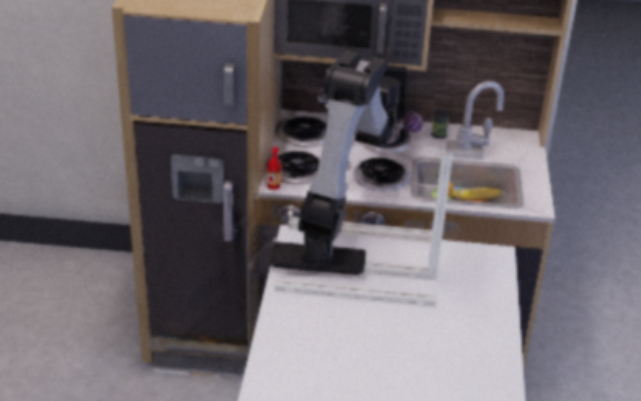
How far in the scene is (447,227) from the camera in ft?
7.983

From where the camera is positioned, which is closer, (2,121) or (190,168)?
(190,168)

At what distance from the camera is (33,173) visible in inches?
120.85

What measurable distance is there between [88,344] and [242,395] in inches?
42.59

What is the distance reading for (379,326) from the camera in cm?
206.0

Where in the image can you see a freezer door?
(159,74)

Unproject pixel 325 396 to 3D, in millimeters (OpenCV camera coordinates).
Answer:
(9, 357, 1902)

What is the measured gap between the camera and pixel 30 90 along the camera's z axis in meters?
2.906

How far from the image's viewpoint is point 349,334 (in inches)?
80.24

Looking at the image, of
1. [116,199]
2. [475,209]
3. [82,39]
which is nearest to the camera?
[475,209]

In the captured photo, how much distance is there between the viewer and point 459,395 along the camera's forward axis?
6.285ft

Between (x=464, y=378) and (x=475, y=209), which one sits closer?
(x=464, y=378)

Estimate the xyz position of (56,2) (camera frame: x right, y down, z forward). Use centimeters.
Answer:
(-69.0, -51.8, 274.1)

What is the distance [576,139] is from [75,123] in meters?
1.850

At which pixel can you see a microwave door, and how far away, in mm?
(330, 13), 2407 mm

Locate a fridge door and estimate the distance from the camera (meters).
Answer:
(199, 214), 2.485 meters

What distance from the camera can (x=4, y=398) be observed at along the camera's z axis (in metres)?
2.694

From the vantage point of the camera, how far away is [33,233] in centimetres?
319.3

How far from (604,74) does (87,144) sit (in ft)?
7.378

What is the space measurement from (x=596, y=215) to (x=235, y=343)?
137.9cm
